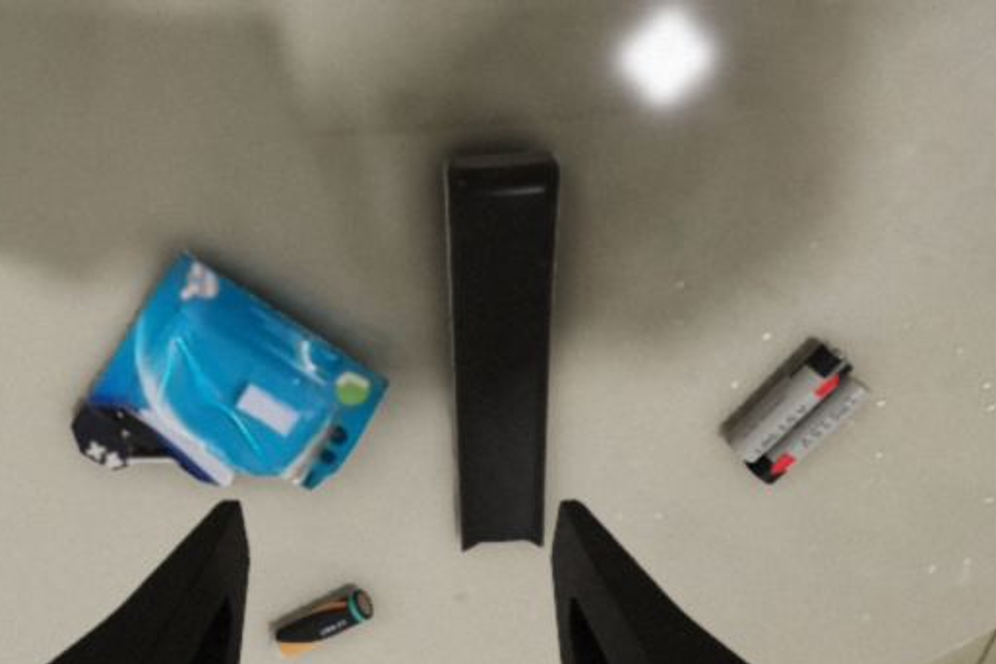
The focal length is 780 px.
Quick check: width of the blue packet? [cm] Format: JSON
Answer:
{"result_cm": 8.8}
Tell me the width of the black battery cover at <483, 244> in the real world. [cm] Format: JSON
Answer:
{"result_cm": 3.4}
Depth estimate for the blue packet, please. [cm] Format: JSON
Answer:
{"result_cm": 27.5}
